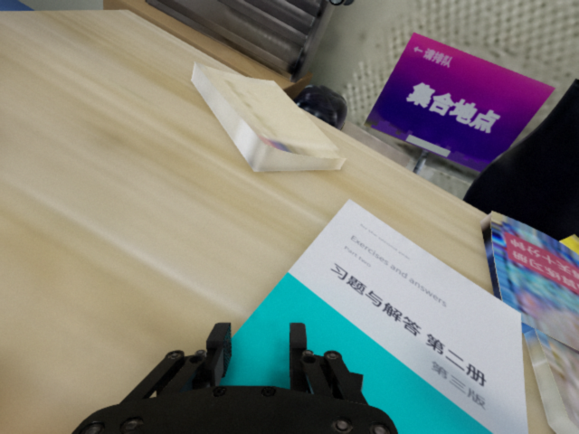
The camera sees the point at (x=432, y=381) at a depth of 0.200 m.
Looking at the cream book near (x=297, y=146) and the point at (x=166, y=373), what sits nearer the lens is the point at (x=166, y=373).
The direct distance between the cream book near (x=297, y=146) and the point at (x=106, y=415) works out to 0.300 m.
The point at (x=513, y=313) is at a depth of 0.277 m.
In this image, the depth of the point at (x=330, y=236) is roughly 0.265 m.
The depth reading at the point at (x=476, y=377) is 0.215 m.
